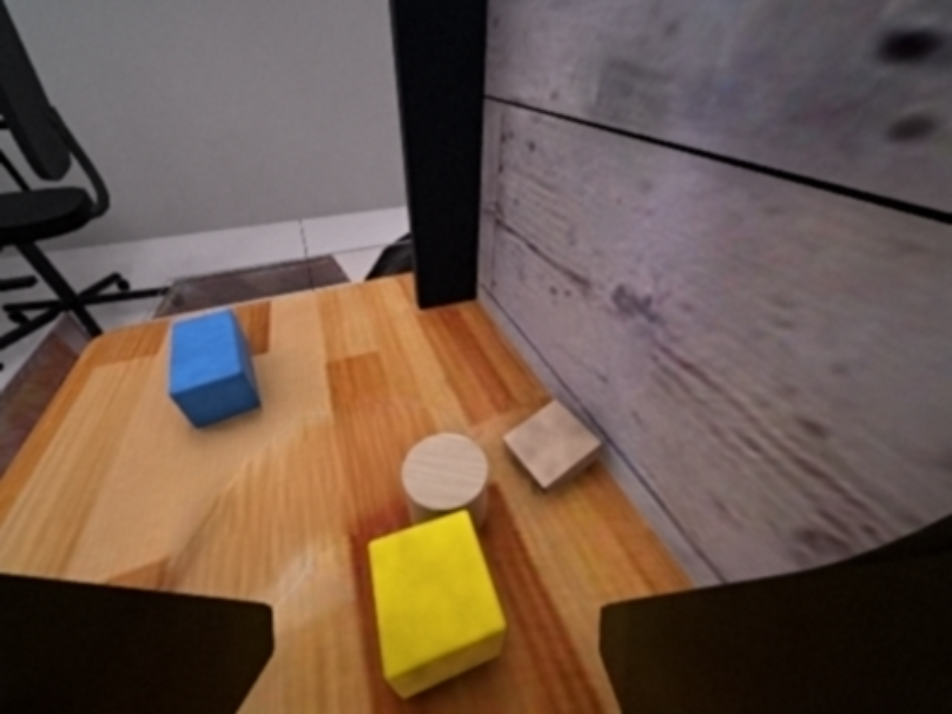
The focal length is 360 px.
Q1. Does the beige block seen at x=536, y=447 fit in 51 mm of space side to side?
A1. Yep

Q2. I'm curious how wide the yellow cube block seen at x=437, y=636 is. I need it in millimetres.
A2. Approximately 30 mm

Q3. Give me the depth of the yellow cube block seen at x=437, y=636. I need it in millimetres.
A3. Approximately 88 mm

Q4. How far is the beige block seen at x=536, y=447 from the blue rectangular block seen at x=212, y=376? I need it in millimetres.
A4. Approximately 151 mm

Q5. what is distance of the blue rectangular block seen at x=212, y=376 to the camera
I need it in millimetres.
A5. Approximately 164 mm

